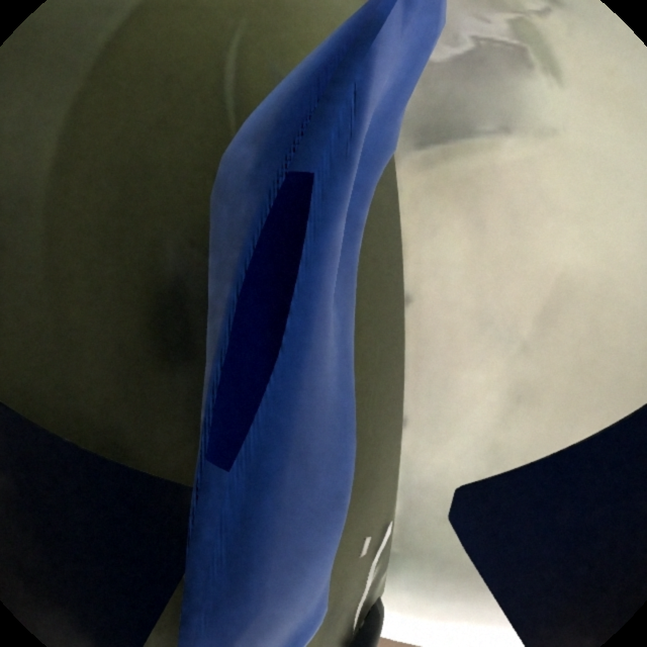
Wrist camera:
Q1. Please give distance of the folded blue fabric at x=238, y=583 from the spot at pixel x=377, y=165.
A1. 0.111 metres or so.

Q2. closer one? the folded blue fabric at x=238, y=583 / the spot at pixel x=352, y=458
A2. the folded blue fabric at x=238, y=583

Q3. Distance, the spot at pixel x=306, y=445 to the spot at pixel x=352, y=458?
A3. My estimate is 0.049 metres.

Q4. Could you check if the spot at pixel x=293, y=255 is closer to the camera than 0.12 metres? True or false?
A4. true

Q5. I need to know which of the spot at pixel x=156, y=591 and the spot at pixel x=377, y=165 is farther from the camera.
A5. The farther one is the spot at pixel x=377, y=165.

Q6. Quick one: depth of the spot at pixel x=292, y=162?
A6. It's about 0.016 metres away.

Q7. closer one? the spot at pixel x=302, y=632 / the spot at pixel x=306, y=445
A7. That's the spot at pixel x=306, y=445.

